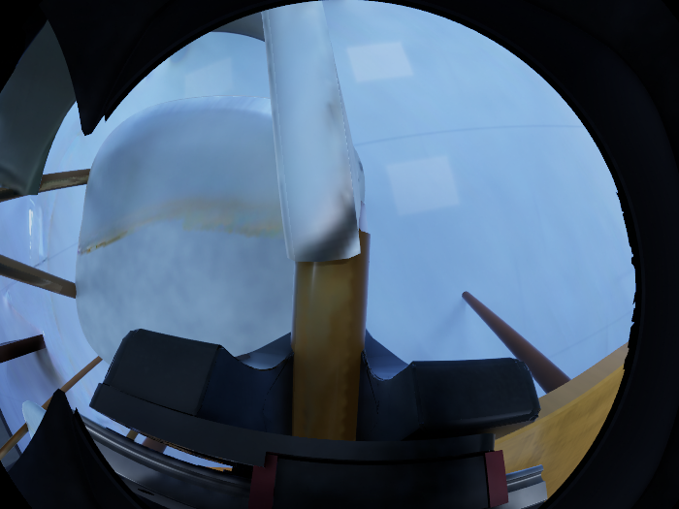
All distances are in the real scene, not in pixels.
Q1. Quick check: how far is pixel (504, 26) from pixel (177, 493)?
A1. 5.7 centimetres

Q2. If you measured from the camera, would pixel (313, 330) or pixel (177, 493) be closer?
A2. pixel (177, 493)

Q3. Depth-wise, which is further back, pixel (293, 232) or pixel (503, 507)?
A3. pixel (293, 232)

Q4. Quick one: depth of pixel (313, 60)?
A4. 7.2 centimetres

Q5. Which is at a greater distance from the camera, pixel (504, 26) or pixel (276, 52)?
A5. pixel (276, 52)

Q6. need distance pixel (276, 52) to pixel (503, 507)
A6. 12.0 centimetres

